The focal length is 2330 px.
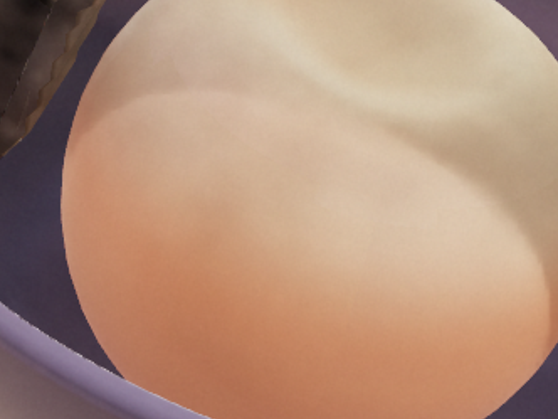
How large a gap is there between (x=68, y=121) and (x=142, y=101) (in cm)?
6.1

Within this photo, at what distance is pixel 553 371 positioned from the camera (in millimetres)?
350

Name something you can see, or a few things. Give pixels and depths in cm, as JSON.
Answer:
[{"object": "orange fruit", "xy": [222, 197], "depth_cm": 29.0}]

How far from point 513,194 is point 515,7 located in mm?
86

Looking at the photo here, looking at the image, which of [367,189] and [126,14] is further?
[126,14]

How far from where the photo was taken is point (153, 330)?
0.987 feet

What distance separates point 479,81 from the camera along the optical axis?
306mm

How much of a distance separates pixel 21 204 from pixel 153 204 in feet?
0.184

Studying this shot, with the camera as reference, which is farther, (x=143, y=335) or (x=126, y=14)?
(x=126, y=14)

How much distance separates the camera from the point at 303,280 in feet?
0.949

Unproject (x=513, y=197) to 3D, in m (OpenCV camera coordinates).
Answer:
(0.030, -0.001, 0.295)

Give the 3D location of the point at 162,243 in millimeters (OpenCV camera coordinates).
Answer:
(-15, 4, 295)

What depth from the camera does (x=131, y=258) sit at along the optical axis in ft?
0.980

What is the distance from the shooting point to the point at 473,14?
31.7 cm

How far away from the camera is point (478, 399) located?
1.009ft

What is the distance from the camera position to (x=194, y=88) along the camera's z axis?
0.969 ft

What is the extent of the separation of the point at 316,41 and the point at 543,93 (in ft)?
0.101
